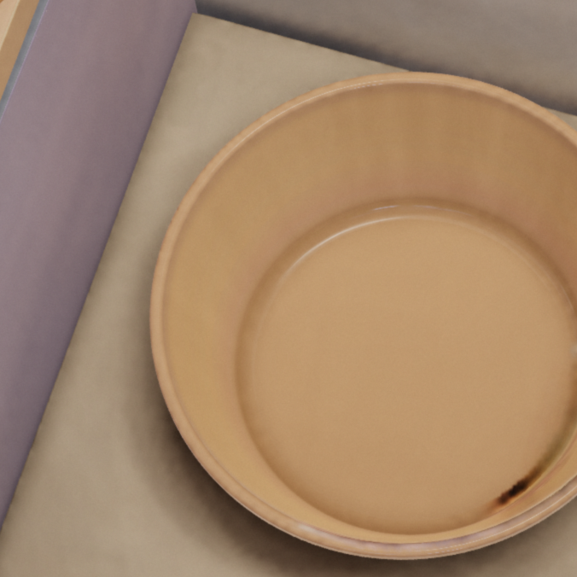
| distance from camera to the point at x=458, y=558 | 0.494 m. |
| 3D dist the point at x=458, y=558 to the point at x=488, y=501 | 0.011 m. |
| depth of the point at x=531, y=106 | 0.481 m. |
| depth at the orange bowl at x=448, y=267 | 0.507 m. |
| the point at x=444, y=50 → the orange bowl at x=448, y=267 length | 0.039 m. |
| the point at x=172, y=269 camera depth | 0.479 m. |
